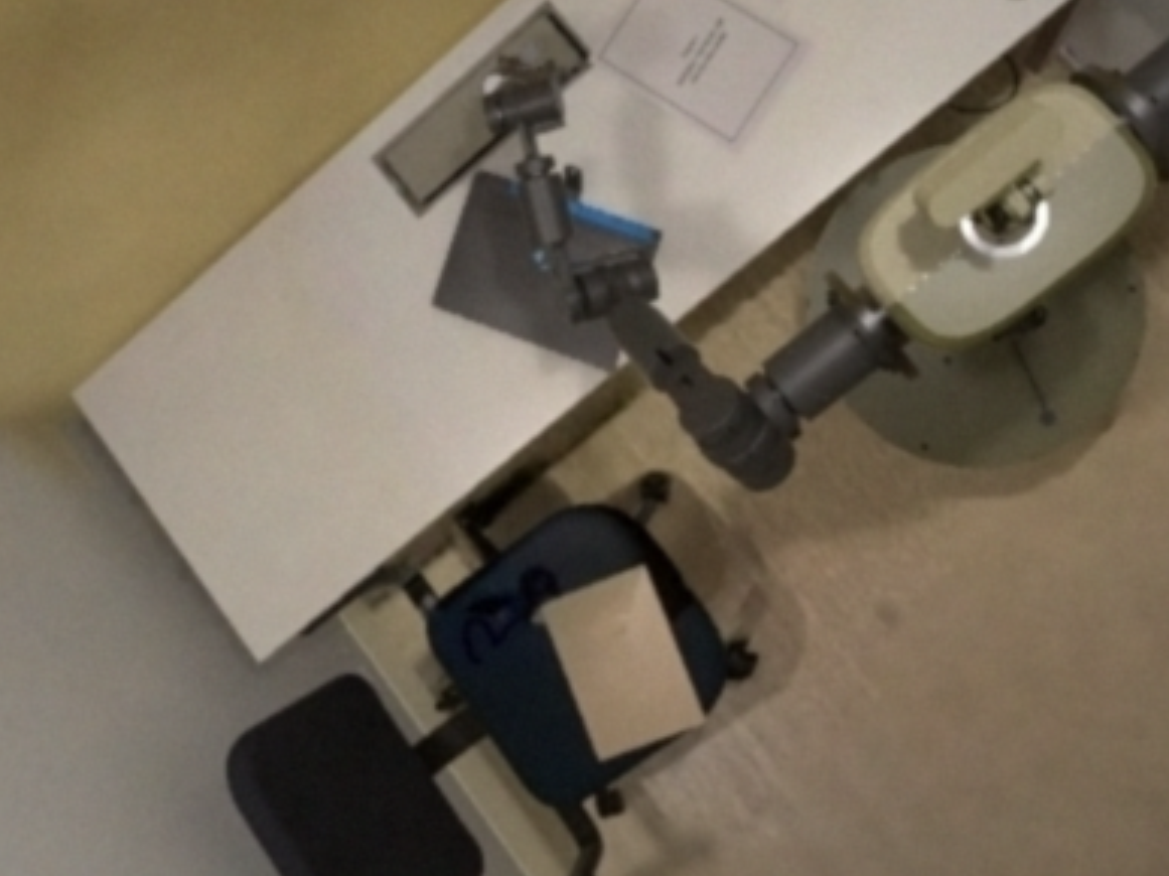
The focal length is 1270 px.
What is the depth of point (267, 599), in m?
2.234
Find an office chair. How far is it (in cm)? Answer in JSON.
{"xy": [294, 789], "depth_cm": 196.1}
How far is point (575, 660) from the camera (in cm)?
231.2
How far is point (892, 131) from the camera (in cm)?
197.5
